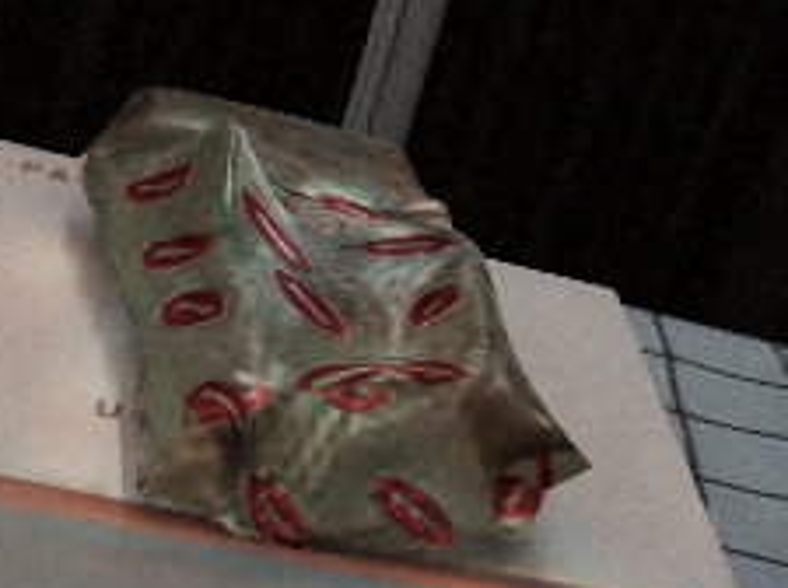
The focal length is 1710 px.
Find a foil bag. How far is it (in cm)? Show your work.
Pixel: (302, 253)
Opposite edges: (137, 349), (493, 284)
Apparent size = sqrt((493 - 137)^2 + (349 - 284)^2) = 362 px
Actual size ≈ 8.2 cm
Distance from the camera = focal length * actual size / apparent size = 1710 * 8.2 / 362 = 38.7 cm
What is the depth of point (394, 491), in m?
0.355
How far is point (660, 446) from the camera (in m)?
0.446
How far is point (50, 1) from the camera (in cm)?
96.0
